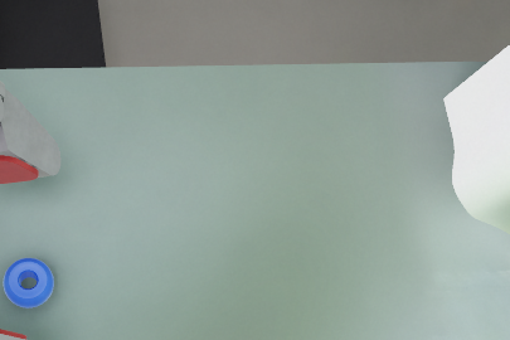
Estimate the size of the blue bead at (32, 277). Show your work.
Actual size ≈ 2.8 cm
Opposite edges: (10, 300), (46, 265)
Size in pixels = sqrt((46 - 10)^2 + (300 - 265)^2) = 50 px
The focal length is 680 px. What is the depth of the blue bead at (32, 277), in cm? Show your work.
Depth = focal length * actual size / size in pixels = 680 * 2.8 / 50 = 38.1 cm
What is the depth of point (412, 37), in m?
1.397
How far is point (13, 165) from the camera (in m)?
0.307
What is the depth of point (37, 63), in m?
0.974
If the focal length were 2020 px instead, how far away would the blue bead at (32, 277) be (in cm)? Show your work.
Depth = focal length * actual size / size in pixels = 2020 * 2.8 / 50 = 113.1 cm
